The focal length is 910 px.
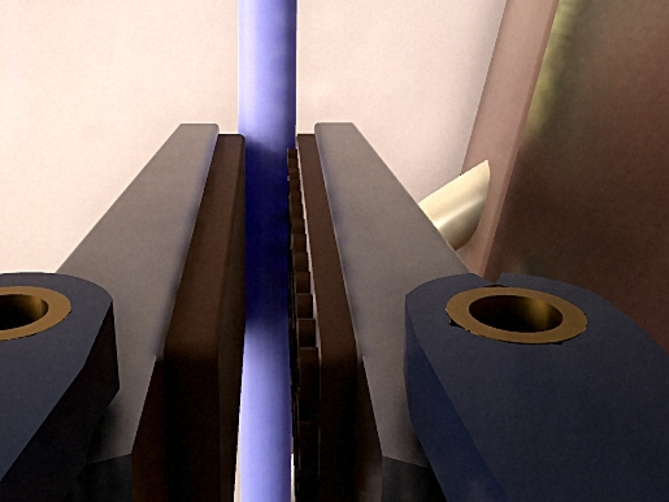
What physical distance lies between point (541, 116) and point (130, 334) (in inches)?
3.36

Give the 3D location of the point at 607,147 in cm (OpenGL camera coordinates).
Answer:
(3.6, 1.4, -12.3)

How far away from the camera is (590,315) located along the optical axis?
42 mm

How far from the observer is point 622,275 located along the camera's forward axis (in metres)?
0.127

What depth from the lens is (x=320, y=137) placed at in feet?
0.308

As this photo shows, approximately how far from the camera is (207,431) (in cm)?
5.1

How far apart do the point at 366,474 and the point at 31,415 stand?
19 mm

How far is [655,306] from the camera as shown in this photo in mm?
128

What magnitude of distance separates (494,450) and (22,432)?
0.016 metres

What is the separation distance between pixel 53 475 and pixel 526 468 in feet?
0.054

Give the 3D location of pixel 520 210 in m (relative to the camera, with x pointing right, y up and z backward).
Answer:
(0.025, 0.006, -0.125)

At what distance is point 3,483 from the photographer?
29mm

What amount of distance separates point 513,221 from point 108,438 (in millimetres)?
93

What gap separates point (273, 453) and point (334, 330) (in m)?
0.056

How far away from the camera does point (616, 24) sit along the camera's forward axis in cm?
12.0

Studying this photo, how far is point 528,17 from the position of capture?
0.436 ft

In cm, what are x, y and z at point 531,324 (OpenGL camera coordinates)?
(0.9, -0.3, -4.4)

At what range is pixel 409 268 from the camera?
59 mm
